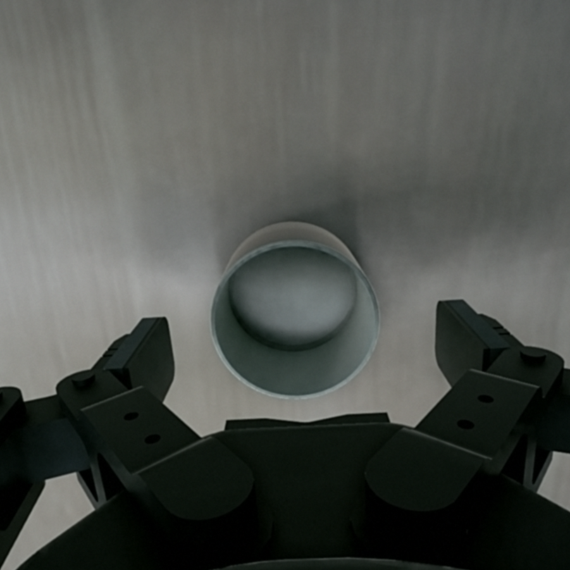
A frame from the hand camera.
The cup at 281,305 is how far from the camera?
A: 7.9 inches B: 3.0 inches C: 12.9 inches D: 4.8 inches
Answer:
A
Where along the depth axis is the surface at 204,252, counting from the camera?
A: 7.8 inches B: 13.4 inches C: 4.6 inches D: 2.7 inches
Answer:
A
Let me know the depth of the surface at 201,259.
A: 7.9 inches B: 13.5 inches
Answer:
A
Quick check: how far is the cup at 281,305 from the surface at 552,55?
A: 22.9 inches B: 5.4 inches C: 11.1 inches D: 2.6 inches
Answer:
B
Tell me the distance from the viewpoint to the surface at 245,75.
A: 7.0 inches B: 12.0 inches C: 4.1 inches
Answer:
A
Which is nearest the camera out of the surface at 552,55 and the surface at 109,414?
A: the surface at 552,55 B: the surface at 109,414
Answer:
B
